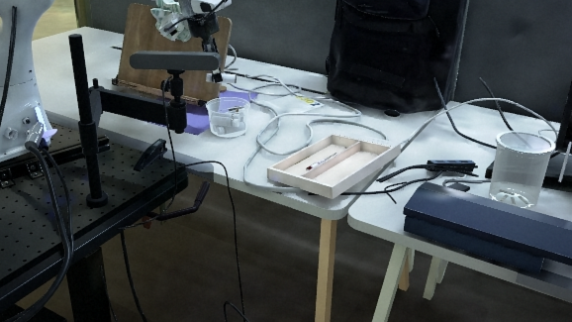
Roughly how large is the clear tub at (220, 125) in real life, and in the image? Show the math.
True span ≈ 10.3 cm
Edges: (208, 117), (248, 117)
Span in the image = 248 - 208 = 40 px
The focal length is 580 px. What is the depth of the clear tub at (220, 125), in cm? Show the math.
Depth = focal length · true span / span in the image = 580 · 10.3 / 40 = 149.3 cm
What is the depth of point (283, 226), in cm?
242.1
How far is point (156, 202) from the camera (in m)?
1.208
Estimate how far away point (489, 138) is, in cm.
152.2
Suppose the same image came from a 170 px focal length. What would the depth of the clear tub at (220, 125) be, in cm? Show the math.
Depth = focal length · true span / span in the image = 170 · 10.3 / 40 = 43.8 cm
